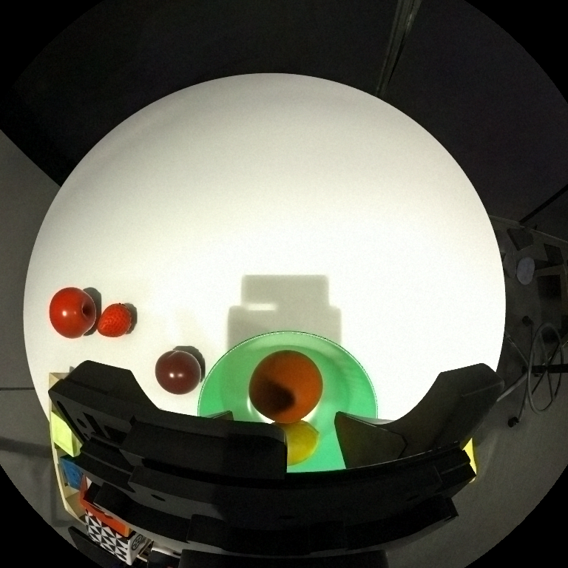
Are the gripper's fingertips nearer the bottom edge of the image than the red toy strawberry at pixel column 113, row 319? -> yes
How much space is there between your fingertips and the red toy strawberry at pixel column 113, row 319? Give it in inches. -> 9.1 inches
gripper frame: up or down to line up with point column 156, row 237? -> up
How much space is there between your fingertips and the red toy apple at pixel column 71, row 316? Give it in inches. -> 11.5 inches
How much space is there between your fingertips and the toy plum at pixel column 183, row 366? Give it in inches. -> 5.0 inches
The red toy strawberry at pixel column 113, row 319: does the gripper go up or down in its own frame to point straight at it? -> up
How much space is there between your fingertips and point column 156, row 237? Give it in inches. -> 11.7 inches
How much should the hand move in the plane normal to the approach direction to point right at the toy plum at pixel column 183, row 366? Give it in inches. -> left by 4.1 inches, down by 0.6 inches
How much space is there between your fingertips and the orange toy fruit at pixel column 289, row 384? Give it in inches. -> 1.7 inches
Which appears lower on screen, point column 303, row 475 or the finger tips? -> point column 303, row 475
